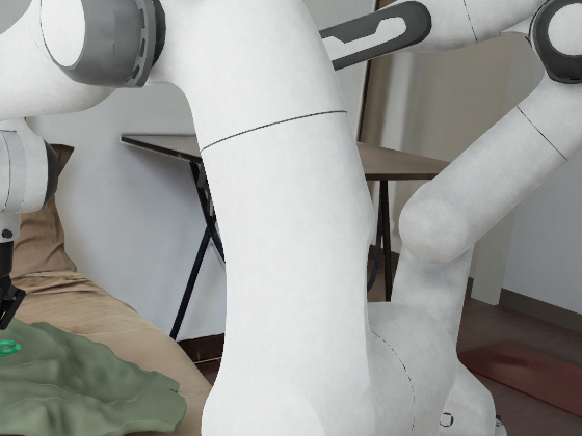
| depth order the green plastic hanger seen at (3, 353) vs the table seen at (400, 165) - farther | the table |
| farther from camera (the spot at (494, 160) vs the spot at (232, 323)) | the spot at (494, 160) |
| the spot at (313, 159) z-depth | 58.1 cm |
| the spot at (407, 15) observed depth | 124.0 cm |
